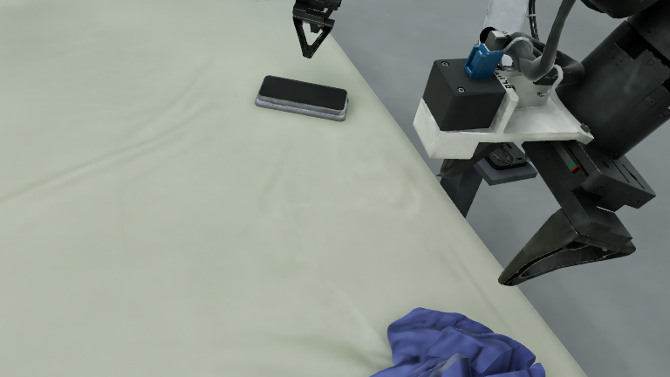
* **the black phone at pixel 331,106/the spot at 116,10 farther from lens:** The spot at 116,10
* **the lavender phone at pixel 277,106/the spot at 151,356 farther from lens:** The lavender phone at pixel 277,106
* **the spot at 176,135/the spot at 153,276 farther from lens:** The spot at 176,135
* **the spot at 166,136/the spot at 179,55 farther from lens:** The spot at 179,55
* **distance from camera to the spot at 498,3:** 779 mm
